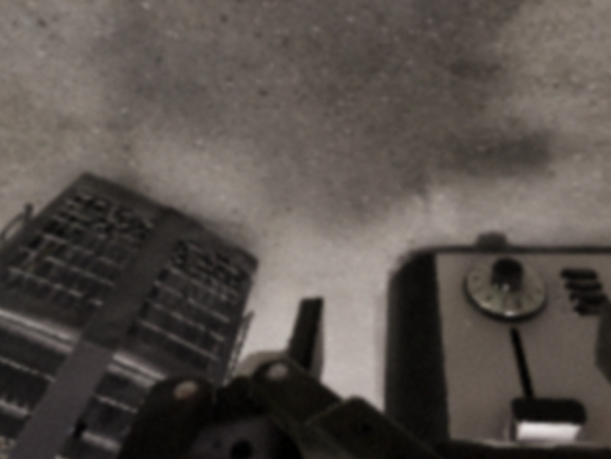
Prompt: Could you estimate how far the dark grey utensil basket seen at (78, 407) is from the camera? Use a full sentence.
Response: As far as I can tell, the dark grey utensil basket seen at (78, 407) is 25.6 cm from the camera.

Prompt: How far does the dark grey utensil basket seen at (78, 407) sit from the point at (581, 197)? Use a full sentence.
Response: The distance of the point at (581, 197) from the dark grey utensil basket seen at (78, 407) is about 31.2 cm.

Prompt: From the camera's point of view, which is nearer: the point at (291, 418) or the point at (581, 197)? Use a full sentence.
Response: In this photo, of the point at (291, 418) and the point at (581, 197), the one closer to the camera is the point at (291, 418).

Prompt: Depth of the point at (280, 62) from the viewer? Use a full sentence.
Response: The depth of the point at (280, 62) is 28.0 cm.

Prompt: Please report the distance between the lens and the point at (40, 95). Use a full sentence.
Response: The distance from the camera to the point at (40, 95) is 32.4 cm.

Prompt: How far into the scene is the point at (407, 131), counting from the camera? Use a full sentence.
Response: Measured from the camera, the point at (407, 131) is 29.4 cm away.

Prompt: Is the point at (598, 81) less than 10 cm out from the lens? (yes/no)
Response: no

